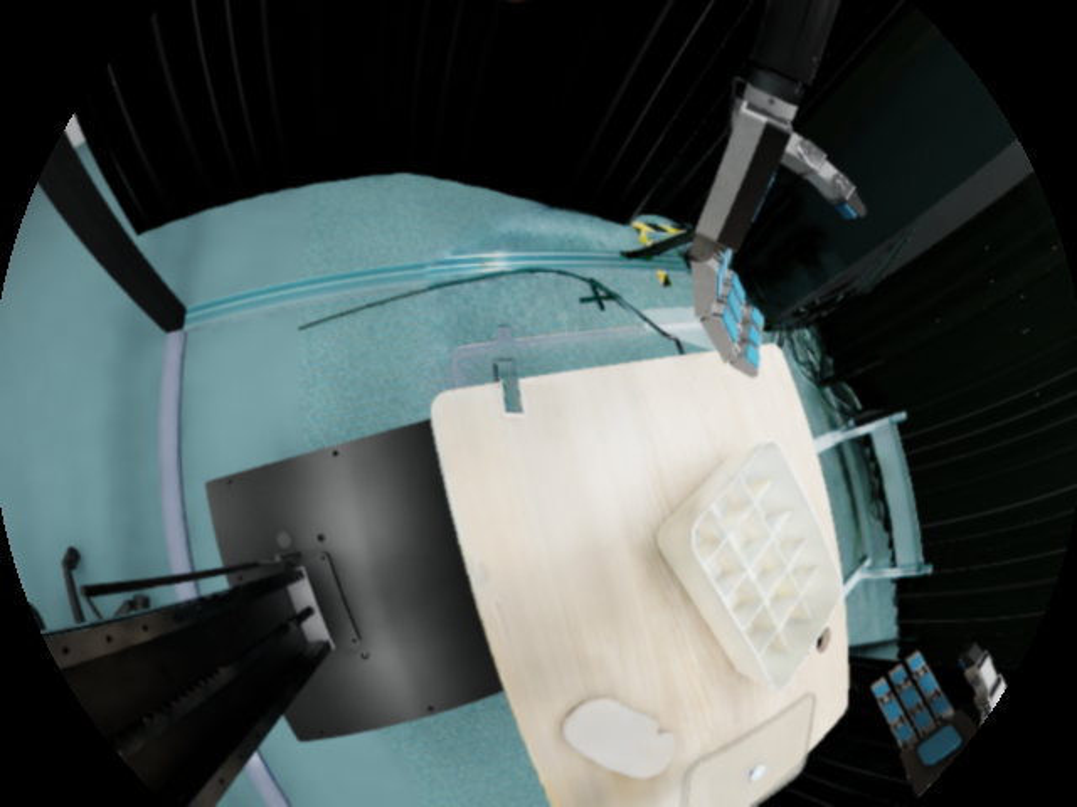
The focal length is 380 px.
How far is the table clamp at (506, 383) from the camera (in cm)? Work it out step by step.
Real span ≈ 6.1 cm
Edge pixels: (503, 358), (510, 411)
Apparent span = √((510 − 503)² + (411 − 358)²) = 53 px
Depth = focal length × real span / apparent span = 380 × 6.1 / 53 = 43.7 cm
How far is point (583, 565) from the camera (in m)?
0.376
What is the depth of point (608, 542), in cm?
39.2
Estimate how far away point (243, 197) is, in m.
1.026
